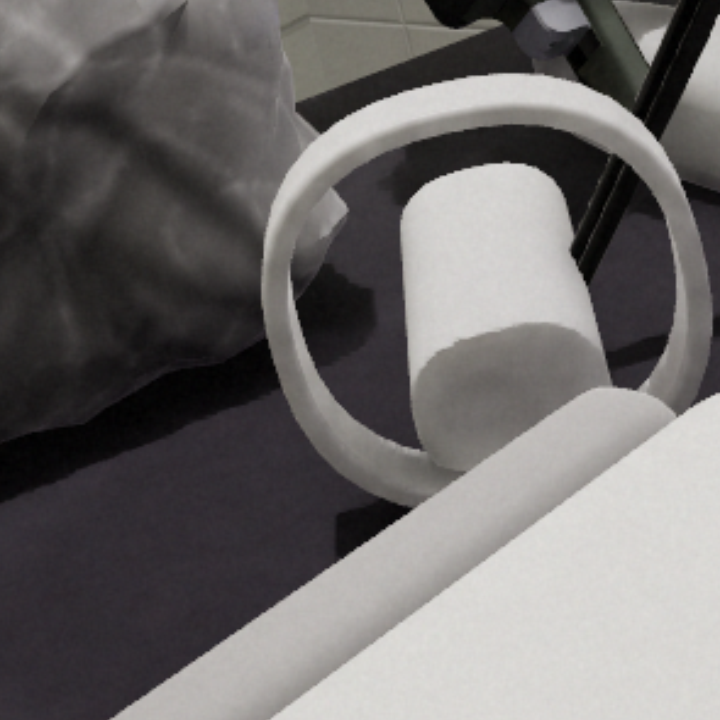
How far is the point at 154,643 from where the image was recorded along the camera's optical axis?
436 millimetres

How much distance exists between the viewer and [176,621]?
442 mm

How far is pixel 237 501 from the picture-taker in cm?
48.1

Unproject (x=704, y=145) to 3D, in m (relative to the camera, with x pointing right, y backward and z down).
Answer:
(0.089, -0.554, -0.055)

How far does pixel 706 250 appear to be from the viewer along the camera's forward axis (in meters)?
0.539

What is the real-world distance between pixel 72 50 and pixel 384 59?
1346 mm

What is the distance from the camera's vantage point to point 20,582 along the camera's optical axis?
0.472 meters

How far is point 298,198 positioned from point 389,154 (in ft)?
0.785

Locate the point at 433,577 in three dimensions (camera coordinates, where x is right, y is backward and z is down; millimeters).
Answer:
(11, -320, 32)

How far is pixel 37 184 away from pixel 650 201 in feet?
0.559

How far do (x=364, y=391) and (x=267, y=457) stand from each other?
32 mm

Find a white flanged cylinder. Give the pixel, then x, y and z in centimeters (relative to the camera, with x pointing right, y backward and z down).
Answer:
(477, 233), at (2.7, -49.4, -2.9)

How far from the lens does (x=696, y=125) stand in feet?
1.814

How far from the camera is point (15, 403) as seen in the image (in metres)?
0.504

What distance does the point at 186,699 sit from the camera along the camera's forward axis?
302 millimetres
